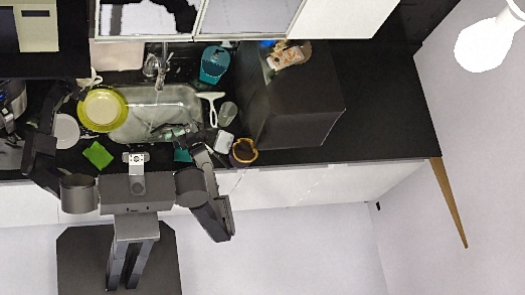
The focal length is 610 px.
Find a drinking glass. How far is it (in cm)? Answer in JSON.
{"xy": [226, 112], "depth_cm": 280.8}
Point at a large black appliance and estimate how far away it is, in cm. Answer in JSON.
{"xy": [309, 95], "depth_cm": 247.5}
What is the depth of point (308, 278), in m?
3.51
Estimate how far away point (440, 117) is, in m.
3.00
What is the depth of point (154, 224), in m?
2.21
